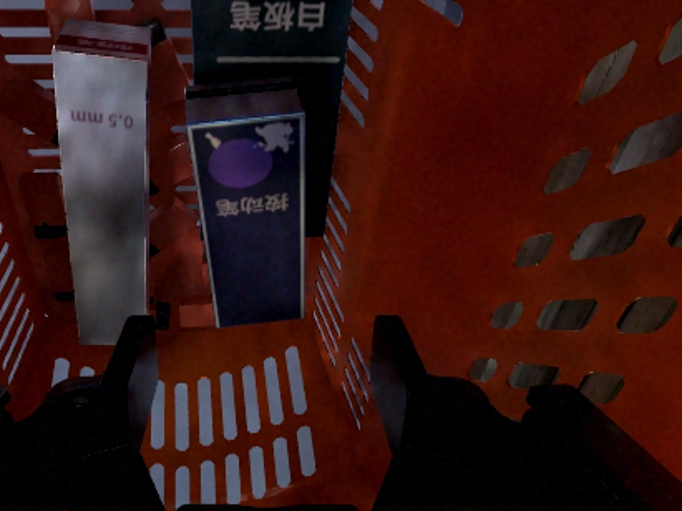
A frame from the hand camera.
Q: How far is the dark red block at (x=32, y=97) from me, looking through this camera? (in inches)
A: 13
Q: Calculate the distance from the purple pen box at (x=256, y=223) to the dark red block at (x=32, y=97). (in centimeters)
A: 14
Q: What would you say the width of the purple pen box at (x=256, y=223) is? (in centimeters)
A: 5
